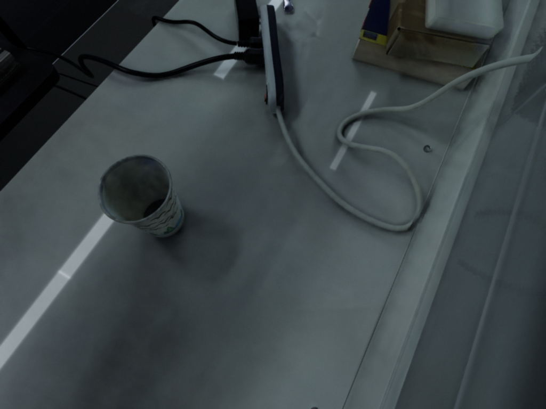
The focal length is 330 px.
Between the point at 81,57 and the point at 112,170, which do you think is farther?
the point at 81,57

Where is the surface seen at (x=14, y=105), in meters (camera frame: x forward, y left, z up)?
(0.573, 0.453, 0.174)

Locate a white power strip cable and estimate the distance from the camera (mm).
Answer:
[508, 60], 353 mm

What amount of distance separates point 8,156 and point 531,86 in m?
1.898

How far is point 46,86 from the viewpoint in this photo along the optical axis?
60.4 cm

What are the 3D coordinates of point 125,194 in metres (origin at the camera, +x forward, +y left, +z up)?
(0.439, 0.198, 0.013)

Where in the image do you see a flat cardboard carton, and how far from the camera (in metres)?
(460, 47), 0.511 metres

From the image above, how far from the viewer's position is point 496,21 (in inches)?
19.31

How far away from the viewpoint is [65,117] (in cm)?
159.1

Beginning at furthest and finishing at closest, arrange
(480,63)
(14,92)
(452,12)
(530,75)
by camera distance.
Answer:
(14,92) > (480,63) > (452,12) > (530,75)

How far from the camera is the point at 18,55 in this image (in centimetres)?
61.6

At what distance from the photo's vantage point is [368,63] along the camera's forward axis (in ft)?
1.970

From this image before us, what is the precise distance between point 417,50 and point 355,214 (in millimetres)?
291

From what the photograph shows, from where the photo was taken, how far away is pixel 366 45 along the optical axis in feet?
1.883

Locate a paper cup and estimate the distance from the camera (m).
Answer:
(149, 191), 0.473 m

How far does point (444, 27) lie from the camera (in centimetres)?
50.3

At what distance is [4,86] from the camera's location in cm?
58.9

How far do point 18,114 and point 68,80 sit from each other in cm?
133.5

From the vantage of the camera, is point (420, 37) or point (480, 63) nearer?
point (420, 37)

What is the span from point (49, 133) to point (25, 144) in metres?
0.114
